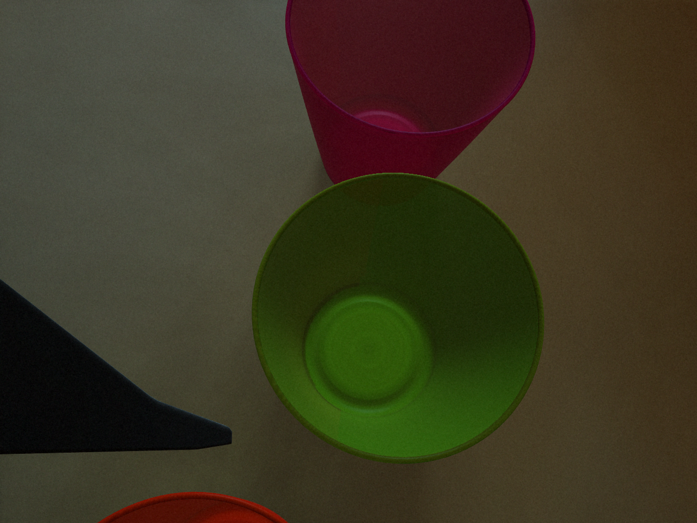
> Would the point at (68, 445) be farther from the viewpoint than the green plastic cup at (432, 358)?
no
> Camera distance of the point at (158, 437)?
90 mm
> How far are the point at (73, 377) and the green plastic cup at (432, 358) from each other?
174 mm
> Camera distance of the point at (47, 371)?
67 mm
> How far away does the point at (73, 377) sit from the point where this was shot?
71 mm
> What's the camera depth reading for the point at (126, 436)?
81 mm
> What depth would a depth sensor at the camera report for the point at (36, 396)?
65 mm
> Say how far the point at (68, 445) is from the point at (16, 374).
13 mm
